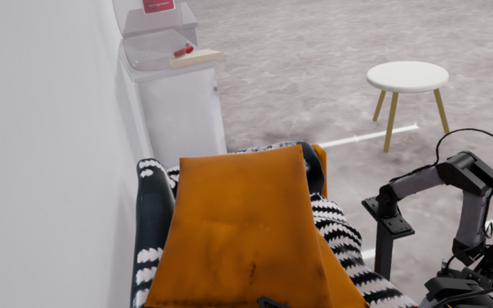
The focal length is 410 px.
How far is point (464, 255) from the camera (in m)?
1.144
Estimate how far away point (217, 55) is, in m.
1.783
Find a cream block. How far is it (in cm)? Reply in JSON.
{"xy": [206, 57], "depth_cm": 176.8}
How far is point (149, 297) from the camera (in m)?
0.852
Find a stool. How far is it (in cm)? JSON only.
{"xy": [434, 75], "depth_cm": 234.1}
